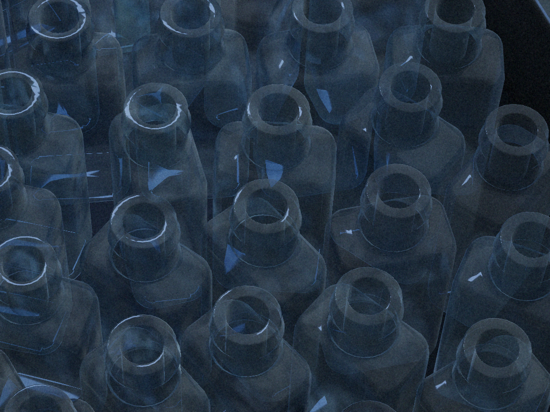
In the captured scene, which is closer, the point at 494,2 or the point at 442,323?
the point at 442,323

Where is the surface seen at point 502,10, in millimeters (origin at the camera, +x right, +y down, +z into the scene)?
(74, -63, 607)

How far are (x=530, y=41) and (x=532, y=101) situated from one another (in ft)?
0.08

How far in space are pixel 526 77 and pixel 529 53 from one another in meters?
0.01

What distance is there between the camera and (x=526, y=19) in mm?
591

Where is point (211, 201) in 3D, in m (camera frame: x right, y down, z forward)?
(-0.020, -0.001, 0.593)

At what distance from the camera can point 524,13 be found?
1.938 feet

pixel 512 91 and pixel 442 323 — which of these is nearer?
pixel 442 323

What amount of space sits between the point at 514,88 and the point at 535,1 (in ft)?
0.14

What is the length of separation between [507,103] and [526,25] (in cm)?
3.5

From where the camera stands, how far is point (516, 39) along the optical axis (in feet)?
1.98

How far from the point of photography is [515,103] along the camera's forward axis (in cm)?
61.7

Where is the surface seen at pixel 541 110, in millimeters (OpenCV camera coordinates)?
(86, -31, 602)

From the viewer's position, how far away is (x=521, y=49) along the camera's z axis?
60.2 centimetres

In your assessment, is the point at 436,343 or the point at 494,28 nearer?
the point at 436,343

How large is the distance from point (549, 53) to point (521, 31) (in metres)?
0.02

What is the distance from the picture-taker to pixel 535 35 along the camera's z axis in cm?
58.8

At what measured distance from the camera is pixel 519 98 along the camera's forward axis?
0.62 m

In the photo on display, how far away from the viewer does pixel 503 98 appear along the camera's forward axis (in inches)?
24.37

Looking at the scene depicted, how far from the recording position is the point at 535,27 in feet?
1.92
